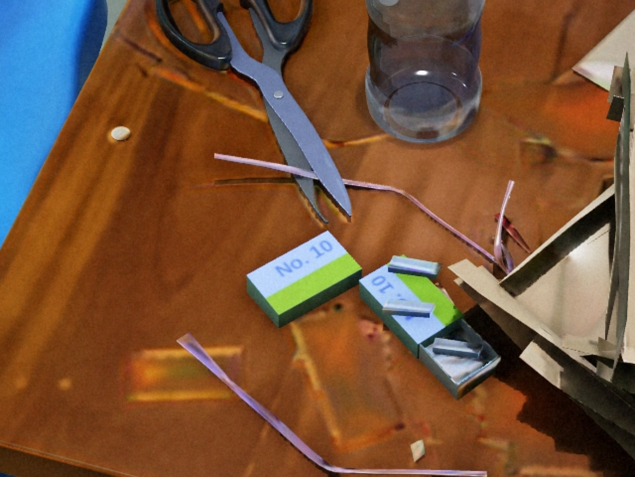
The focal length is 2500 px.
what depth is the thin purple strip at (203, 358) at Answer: 1.29 m.
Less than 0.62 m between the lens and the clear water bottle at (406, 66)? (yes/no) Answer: No.
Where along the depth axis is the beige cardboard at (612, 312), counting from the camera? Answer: 1.22 m.
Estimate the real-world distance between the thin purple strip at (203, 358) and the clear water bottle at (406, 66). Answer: 0.19 m.
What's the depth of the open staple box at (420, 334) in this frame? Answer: 1.28 m.
